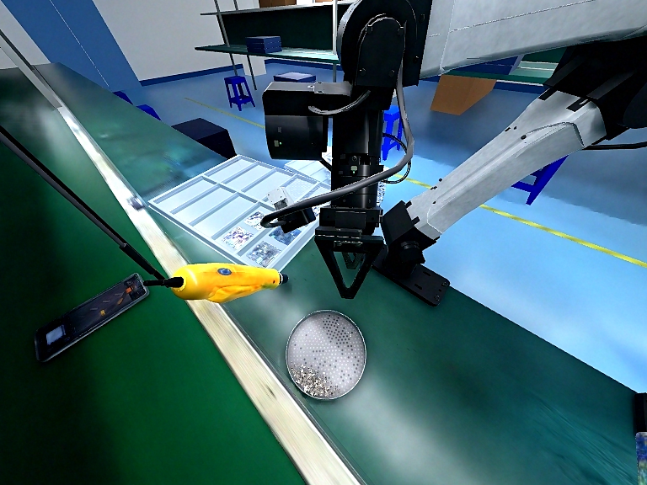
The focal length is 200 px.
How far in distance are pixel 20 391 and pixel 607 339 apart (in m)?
2.182

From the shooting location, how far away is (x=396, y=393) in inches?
11.74

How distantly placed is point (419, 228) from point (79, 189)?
1121 mm

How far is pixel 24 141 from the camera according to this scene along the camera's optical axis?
1033 millimetres

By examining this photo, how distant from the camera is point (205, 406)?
0.299 metres

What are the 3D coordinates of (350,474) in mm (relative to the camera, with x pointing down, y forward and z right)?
(286, 243, 33)

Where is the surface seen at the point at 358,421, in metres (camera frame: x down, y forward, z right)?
(0.253, 0.279, 0.049)

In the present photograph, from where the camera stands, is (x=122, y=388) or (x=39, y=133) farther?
(x=39, y=133)

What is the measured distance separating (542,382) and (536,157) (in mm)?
332

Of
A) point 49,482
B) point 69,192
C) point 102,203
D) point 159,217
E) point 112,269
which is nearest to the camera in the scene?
point 69,192

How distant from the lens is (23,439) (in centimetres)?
28.2

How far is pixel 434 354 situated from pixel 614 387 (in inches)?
9.96

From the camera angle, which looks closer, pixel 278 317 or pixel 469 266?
pixel 278 317

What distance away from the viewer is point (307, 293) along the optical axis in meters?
0.411

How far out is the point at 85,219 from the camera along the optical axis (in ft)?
1.969

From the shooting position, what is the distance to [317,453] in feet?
0.840

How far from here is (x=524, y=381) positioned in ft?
0.995
